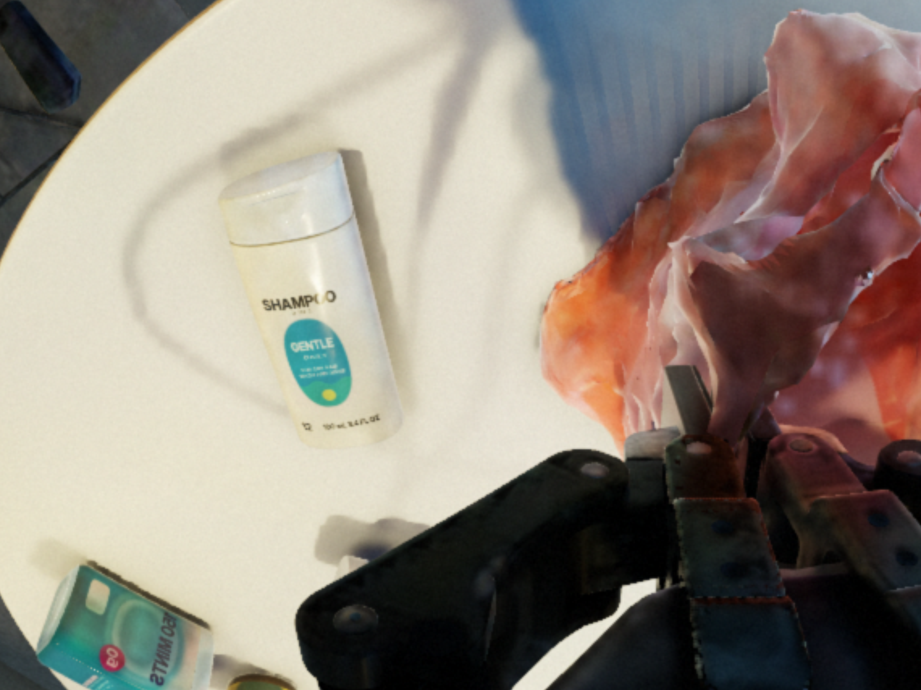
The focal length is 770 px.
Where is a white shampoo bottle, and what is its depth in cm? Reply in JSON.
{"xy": [336, 298], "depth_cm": 26.1}
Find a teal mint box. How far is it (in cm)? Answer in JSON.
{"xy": [100, 652], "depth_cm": 32.0}
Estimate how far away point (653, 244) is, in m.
0.280
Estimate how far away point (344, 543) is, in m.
0.364
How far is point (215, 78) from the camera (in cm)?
24.3
